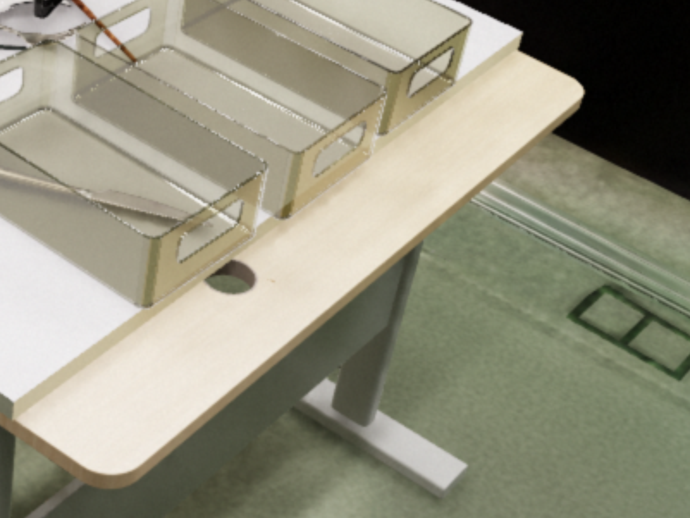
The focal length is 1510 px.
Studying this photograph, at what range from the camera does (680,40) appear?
8.317 ft

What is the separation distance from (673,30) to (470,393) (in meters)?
0.78

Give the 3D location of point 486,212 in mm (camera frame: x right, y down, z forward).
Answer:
(235, -78, 2524)

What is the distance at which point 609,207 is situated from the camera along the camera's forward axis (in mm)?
2610

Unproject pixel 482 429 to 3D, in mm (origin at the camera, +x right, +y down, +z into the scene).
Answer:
(191, 237, 2110)

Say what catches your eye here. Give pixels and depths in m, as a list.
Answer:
- see-through plastic bin (69,112): 1.384 m
- steel table knife (105,195): 1.304 m

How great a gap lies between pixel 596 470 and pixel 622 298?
405 millimetres

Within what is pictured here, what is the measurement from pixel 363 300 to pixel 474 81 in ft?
1.05

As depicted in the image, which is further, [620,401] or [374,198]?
[620,401]

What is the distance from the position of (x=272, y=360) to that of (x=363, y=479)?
790mm

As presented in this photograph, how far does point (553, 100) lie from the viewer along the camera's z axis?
5.301 ft

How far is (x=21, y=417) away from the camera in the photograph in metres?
1.12

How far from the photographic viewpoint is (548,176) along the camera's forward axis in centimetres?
265.2

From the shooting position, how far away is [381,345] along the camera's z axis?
76.34 inches

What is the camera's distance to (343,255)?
1344 millimetres

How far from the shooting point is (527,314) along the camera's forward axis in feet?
7.66
